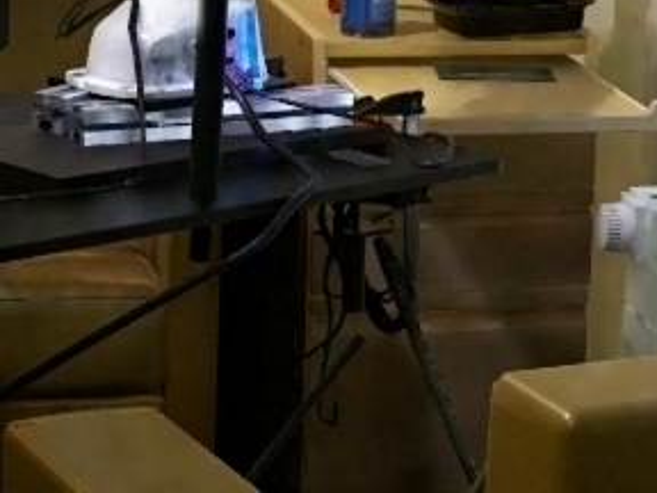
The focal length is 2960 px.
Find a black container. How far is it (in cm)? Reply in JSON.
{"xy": [473, 10], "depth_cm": 395.0}
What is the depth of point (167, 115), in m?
3.14
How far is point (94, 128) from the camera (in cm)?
311.1
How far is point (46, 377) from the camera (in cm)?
369.3
